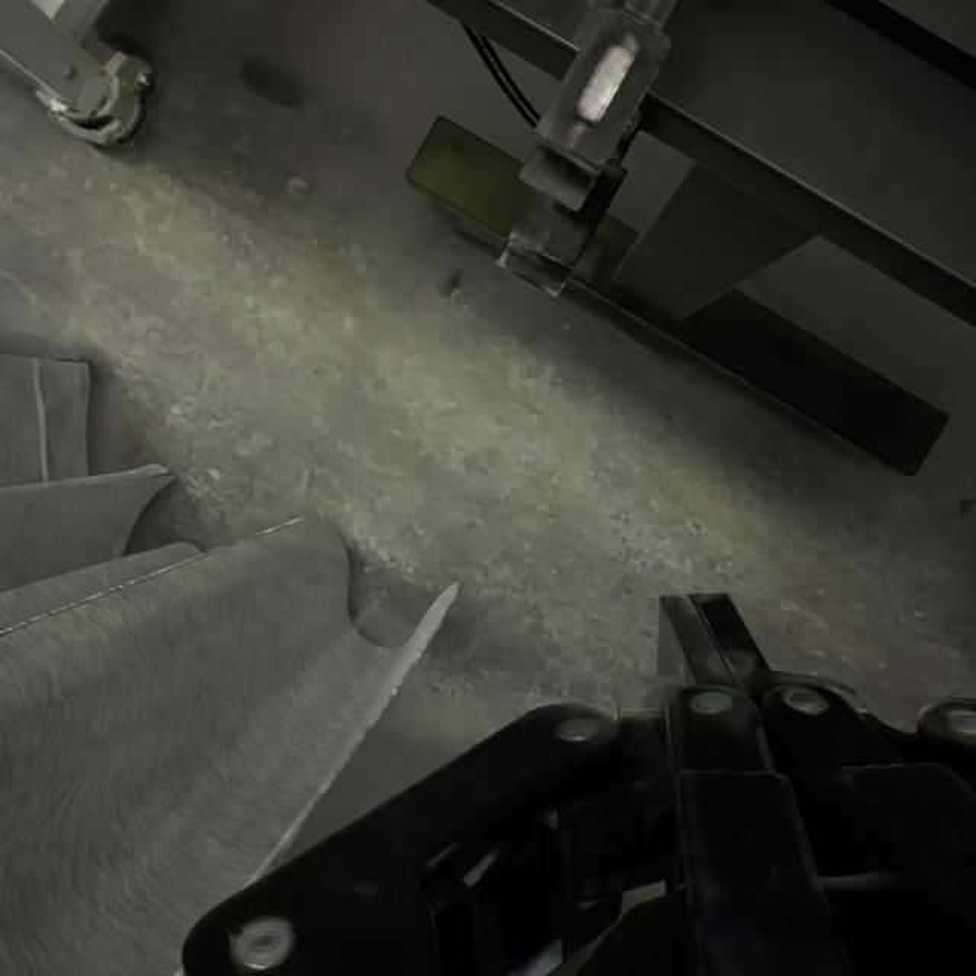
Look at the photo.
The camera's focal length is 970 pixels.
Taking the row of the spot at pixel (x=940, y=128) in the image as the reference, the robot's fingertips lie below it.
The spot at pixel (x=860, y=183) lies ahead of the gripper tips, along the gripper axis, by 11.5 cm.
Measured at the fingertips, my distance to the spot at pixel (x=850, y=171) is 15.6 cm.
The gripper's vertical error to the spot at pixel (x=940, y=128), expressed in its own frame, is 9.5 cm up.
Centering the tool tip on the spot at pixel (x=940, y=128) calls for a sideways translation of 8.4 cm to the right.
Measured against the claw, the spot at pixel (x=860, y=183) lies right.
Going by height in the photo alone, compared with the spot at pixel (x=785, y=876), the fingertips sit higher.
